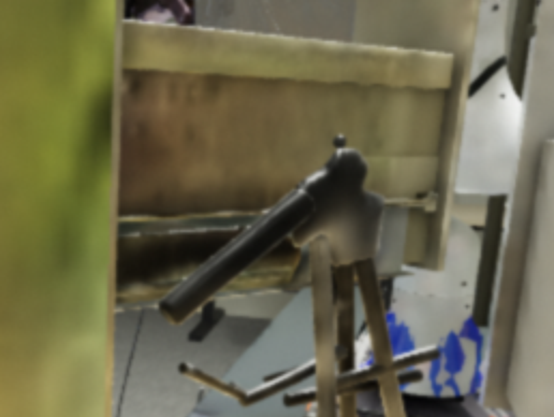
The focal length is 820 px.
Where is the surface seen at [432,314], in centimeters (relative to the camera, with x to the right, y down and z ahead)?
(21.1, 15.0, 117.5)

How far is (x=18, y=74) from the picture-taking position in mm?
436

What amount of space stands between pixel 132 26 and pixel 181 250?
144 millimetres

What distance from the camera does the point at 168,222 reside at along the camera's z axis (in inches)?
21.78

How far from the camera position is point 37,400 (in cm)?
46.5

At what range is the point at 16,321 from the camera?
45.0 centimetres

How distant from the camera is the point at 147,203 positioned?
0.541 m

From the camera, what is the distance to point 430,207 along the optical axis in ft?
2.380

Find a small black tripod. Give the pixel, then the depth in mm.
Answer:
(340, 237), 435 mm

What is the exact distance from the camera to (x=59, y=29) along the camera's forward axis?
0.450 m

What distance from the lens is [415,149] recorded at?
722 millimetres

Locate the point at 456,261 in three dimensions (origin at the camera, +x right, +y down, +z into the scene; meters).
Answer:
(0.238, 0.076, 1.171)

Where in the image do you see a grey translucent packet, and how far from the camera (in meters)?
(280, 3), 0.607 meters

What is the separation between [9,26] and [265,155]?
229 mm
